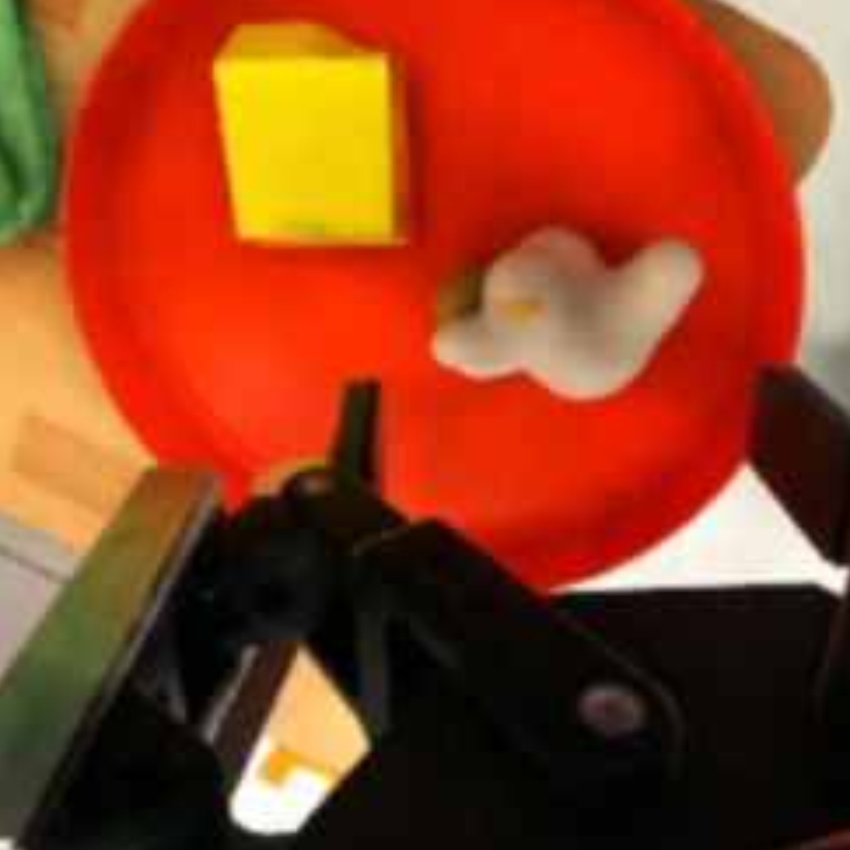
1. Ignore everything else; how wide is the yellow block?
roughly 4.2 centimetres
